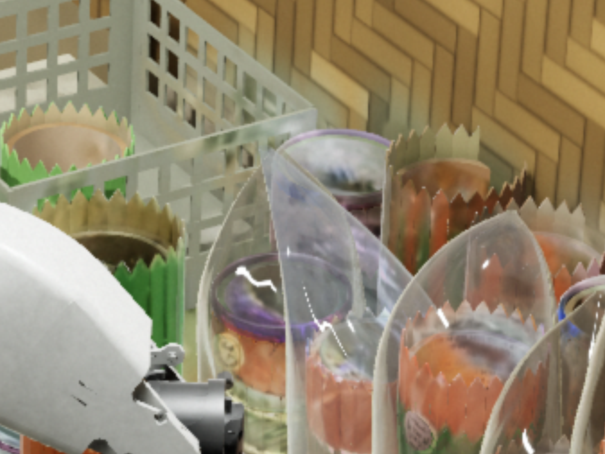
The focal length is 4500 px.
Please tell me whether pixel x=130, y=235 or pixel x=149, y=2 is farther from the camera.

pixel x=149, y=2

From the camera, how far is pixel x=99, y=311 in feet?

8.1

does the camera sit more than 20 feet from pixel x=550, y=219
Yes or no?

No

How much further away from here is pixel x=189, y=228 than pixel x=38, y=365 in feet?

2.1

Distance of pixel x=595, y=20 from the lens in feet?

9.2

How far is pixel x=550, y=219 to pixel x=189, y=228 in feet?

1.1

